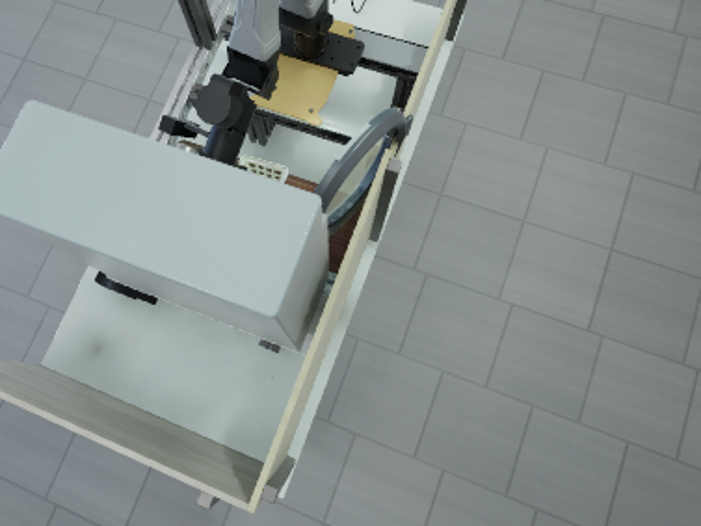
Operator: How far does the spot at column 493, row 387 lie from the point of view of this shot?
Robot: 1.85 m
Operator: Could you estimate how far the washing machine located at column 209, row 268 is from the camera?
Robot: 0.54 m
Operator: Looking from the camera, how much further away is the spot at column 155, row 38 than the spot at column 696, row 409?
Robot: 0.29 m
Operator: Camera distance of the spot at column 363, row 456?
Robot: 1.78 m
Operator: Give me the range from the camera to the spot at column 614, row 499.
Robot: 1.78 m
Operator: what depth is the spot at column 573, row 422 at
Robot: 1.84 m
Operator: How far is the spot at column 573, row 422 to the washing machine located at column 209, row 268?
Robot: 1.64 m
